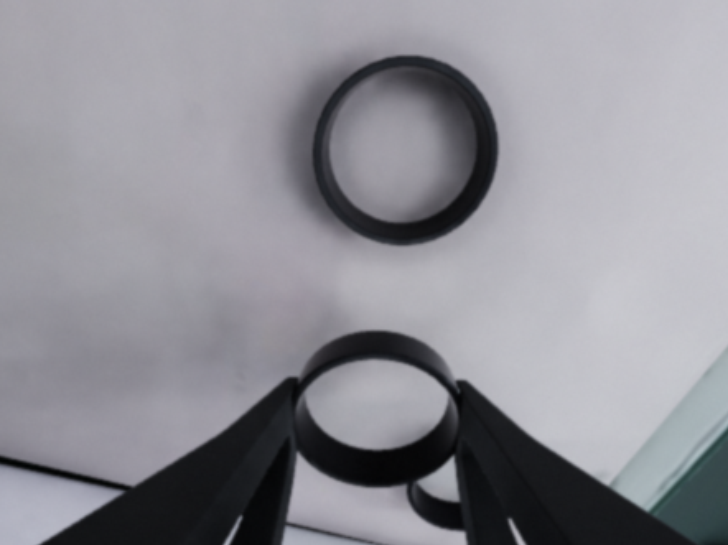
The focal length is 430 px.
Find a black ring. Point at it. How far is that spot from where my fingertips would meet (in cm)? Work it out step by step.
Where the fingertips would meet: at (376, 397), depth: about 11.5 cm
Black ring: at (387, 470), depth: about 11.6 cm
Forward = object depth - fingertip depth = 11.6 - 11.5 = 0.1 cm
Right of the fingertips: about 0.3 cm
Down from the fingertips: about 2.0 cm
Total distance = sqrt(forward^2 + right^2 + down^2) = sqrt(0.1^2 + 0.3^2 + 2.0^2) = 2.0 cm
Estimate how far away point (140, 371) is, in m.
0.142
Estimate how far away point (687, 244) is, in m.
0.121
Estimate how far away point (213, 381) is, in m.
0.144
